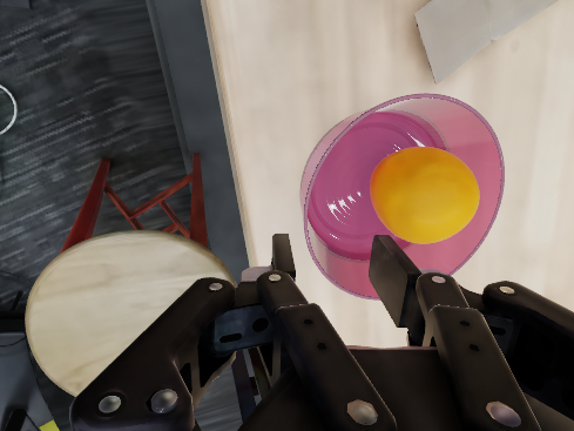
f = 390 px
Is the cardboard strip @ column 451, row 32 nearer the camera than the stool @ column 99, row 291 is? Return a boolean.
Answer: true
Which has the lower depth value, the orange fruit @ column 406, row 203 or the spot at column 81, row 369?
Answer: the orange fruit @ column 406, row 203
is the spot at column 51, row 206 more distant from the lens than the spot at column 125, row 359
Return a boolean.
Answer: true
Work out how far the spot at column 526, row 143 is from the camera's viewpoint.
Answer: That's 28.6 centimeters.
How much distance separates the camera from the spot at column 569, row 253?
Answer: The depth is 33.7 centimeters.
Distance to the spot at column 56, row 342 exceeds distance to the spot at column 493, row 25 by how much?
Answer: By about 32.6 centimeters.
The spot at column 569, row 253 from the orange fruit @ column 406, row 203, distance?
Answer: My estimate is 20.6 centimeters.
